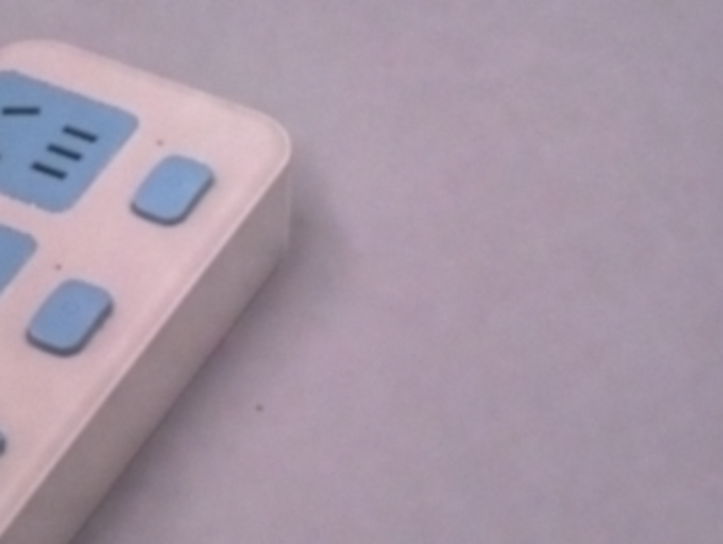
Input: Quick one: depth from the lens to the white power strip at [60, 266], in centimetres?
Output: 69.6 centimetres.
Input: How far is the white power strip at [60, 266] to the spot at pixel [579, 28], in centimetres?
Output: 15.9 centimetres.
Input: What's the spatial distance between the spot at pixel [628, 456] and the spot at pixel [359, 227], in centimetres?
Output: 8.2 centimetres.
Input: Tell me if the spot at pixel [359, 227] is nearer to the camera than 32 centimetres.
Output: No.
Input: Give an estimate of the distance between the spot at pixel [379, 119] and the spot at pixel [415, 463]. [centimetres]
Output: 10.2 centimetres.
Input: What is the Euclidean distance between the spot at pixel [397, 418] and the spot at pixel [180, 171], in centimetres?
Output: 6.5 centimetres.
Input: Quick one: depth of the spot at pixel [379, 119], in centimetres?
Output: 77.6 centimetres.
